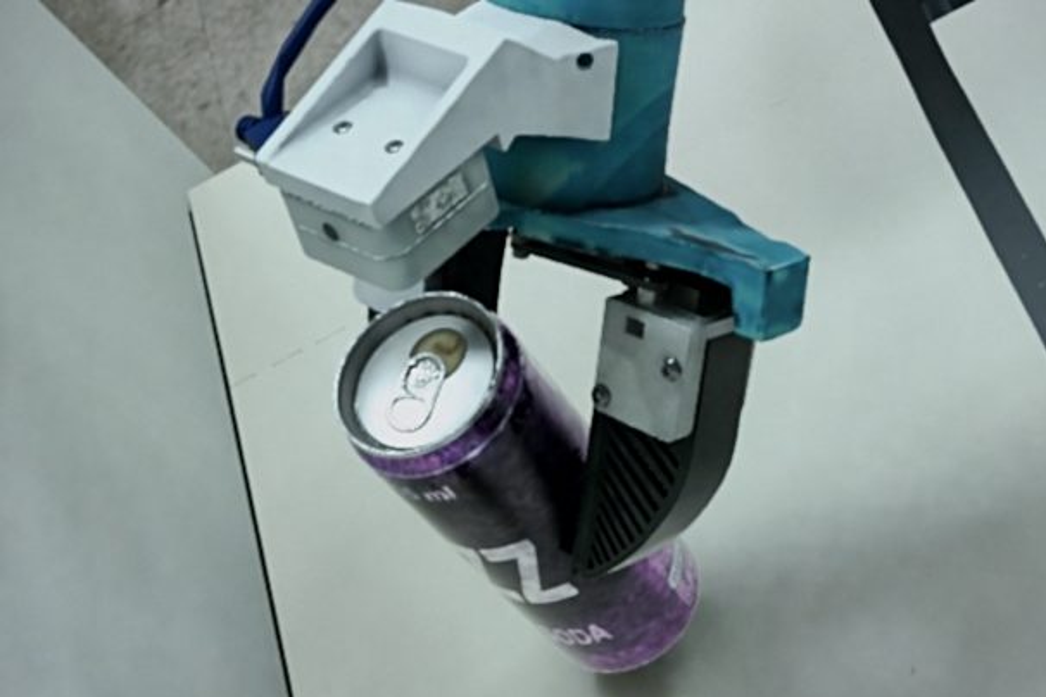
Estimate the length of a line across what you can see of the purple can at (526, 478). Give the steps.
Physical span ≈ 5.5 cm
Opposite edges: (455, 550), (585, 419)
Span in the image = √((585 - 455)² + (550 - 419)²) = 185 px
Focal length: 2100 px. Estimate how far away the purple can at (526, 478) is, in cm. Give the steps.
Distance = focal length × physical span / span in the image = 2100 × 5.5 / 185 = 62.4 cm
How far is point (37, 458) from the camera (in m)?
0.68
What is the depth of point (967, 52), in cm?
78.4
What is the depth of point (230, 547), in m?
0.79
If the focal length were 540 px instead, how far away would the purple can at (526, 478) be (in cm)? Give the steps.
Distance = focal length × physical span / span in the image = 540 × 5.5 / 185 = 16.1 cm
